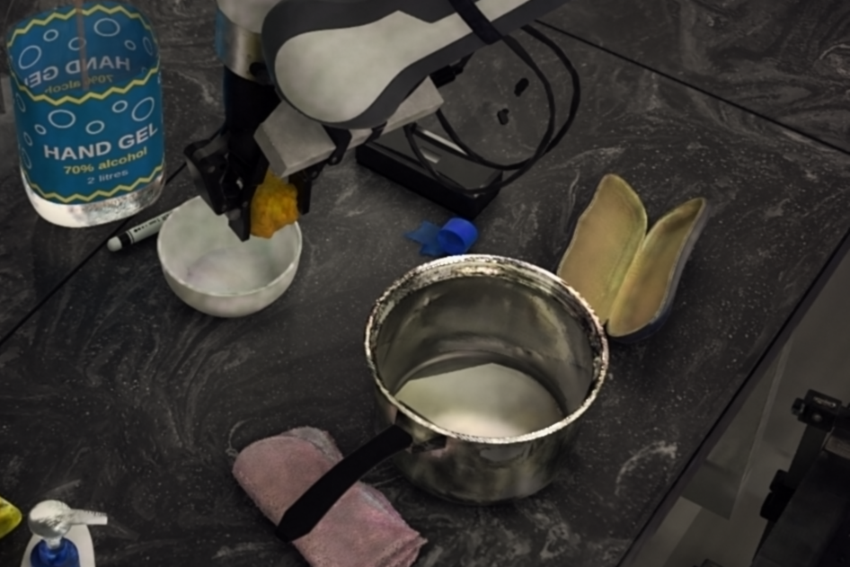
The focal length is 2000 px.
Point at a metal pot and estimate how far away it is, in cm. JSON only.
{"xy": [500, 420], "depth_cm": 153.6}
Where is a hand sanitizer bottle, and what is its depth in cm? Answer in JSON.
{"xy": [76, 120], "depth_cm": 157.2}
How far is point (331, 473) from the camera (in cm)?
136.5
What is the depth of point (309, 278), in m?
1.64
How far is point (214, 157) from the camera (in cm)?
145.5
